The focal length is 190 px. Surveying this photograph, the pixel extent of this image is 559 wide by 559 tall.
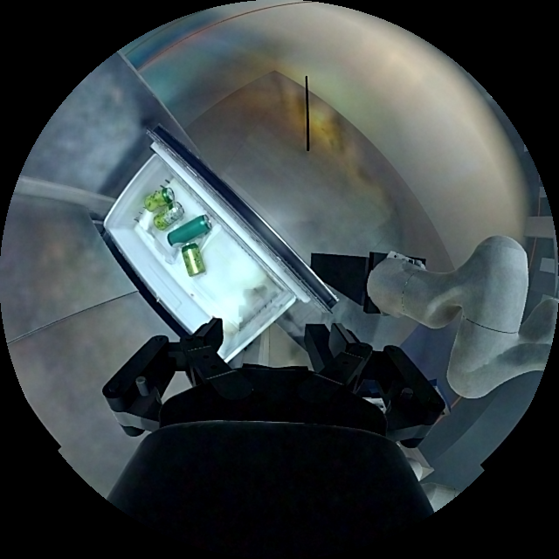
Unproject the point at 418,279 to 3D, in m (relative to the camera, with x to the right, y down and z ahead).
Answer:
(0.275, 0.001, 0.313)

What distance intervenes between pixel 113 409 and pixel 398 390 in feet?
0.403

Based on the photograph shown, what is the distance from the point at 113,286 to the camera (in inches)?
14.02

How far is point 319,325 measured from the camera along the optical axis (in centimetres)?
132.1

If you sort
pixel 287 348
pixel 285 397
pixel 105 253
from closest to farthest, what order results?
pixel 285 397
pixel 105 253
pixel 287 348

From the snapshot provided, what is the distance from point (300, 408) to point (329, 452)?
37 millimetres

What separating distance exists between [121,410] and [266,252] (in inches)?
17.23

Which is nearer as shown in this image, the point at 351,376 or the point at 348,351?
the point at 351,376

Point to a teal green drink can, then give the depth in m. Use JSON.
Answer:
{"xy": [196, 229], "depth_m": 0.596}

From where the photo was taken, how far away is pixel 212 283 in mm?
685

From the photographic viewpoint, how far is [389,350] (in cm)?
9.3

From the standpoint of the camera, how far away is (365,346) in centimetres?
9.8

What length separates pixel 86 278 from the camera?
28.5 cm

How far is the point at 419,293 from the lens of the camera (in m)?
0.296

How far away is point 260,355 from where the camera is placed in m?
0.670

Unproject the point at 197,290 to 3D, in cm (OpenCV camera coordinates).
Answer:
(-30.8, 4.1, 68.3)

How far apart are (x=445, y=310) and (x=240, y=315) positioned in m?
0.638

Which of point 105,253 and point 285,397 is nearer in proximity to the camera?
point 285,397
